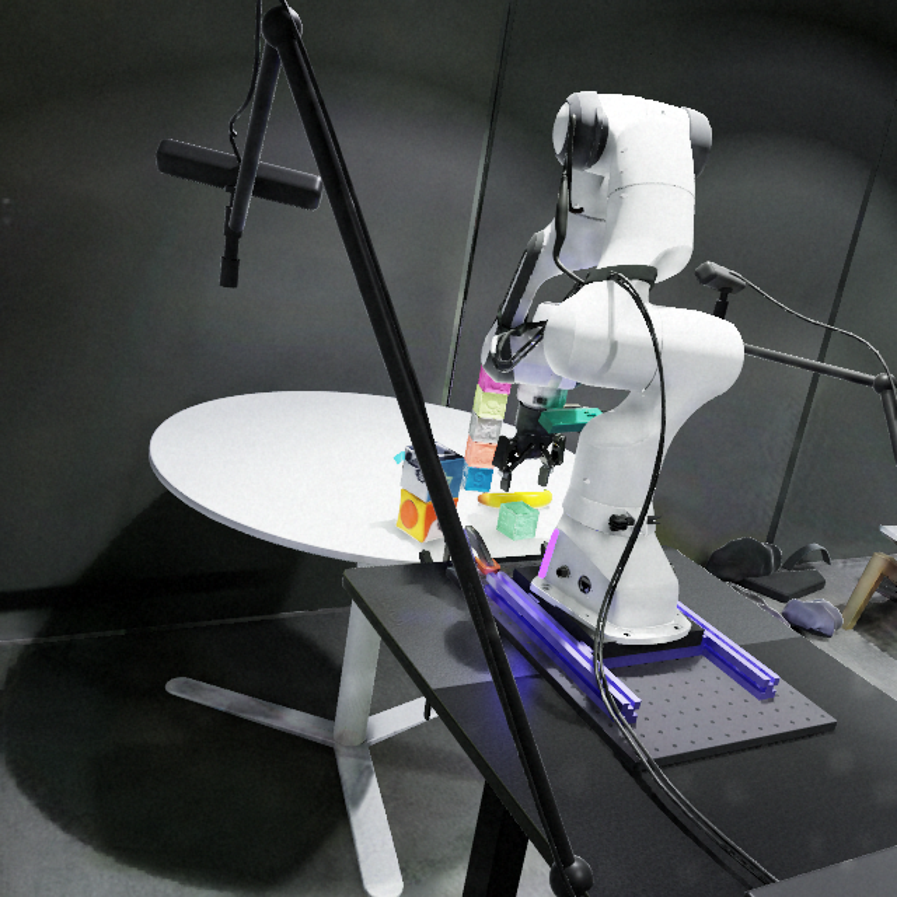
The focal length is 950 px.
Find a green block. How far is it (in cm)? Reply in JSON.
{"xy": [520, 513], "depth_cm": 174.4}
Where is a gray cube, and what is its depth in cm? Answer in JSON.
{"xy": [475, 429], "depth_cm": 191.4}
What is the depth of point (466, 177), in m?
2.564
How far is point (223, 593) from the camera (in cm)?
267.2
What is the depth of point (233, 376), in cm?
246.3
